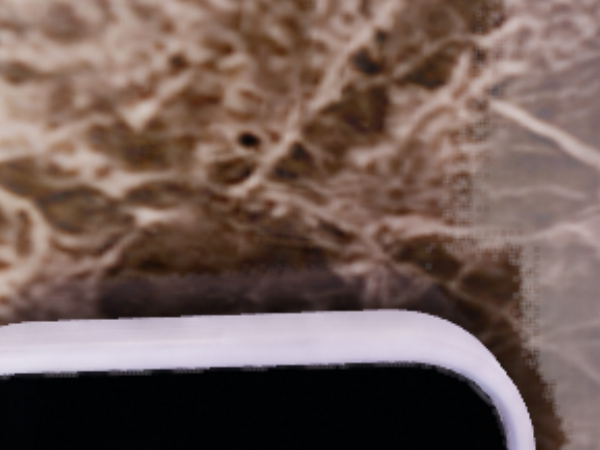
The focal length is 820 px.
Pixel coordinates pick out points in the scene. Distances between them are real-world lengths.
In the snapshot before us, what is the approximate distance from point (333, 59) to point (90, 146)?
0.106 feet

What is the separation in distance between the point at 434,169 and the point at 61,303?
0.051 metres

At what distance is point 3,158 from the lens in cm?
10.1

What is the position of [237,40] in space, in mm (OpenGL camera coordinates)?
(-8, 23, -100)

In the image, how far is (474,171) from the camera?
0.106 m

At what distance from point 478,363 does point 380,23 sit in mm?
42

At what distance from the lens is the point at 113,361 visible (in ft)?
0.308

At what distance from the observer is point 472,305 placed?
0.110 m

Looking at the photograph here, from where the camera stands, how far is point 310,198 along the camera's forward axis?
0.105 m

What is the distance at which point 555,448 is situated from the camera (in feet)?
0.381

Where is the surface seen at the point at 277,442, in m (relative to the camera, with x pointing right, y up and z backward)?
(-0.003, -0.025, -0.098)

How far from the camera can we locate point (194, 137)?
0.102 metres

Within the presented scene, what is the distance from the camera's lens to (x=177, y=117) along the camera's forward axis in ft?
0.333

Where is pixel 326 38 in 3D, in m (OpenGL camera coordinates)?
(0.003, 0.023, -0.101)

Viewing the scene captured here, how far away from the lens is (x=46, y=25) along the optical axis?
9.8 cm
